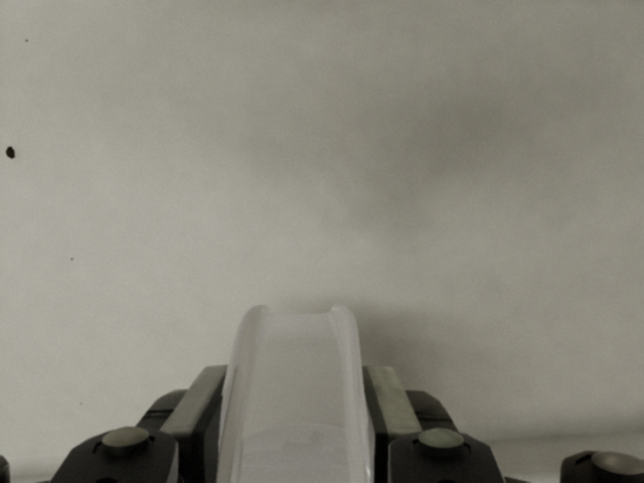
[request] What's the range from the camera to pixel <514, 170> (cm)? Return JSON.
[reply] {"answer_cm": 21.1}
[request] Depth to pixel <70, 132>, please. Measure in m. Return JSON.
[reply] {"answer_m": 0.206}
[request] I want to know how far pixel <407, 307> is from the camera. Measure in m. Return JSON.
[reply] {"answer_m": 0.220}
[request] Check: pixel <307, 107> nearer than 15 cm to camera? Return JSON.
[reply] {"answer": false}
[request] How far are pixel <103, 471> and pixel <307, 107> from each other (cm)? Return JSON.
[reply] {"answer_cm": 15.9}
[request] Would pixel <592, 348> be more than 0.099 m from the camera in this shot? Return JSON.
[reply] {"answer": true}
